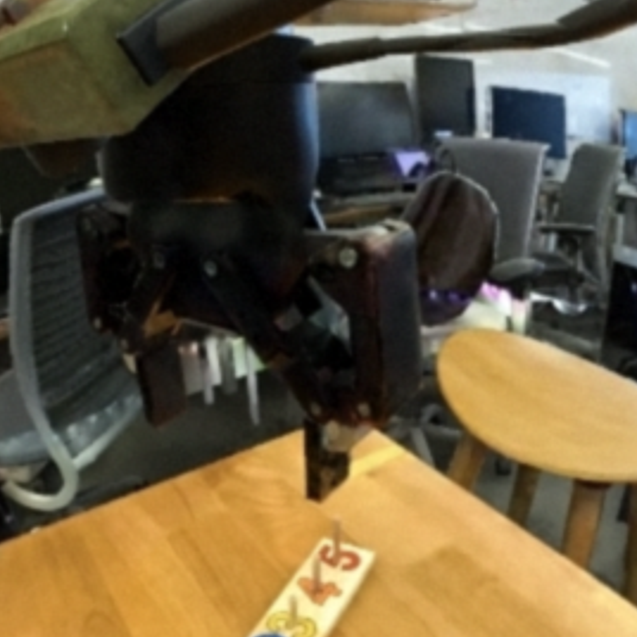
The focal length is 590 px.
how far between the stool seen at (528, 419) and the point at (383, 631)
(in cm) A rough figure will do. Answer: Taking depth into account, the stool seen at (528, 419) and the point at (383, 631) are 36 centimetres apart.
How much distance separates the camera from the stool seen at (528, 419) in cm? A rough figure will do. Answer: From where the picture was taken, the stool seen at (528, 419) is about 68 centimetres away.
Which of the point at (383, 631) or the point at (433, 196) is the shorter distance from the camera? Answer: Comparing how far the point at (383, 631) and the point at (433, 196) are from the camera, the nearer is the point at (383, 631).
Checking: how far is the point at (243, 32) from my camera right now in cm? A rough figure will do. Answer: The distance from the camera to the point at (243, 32) is 8 centimetres.
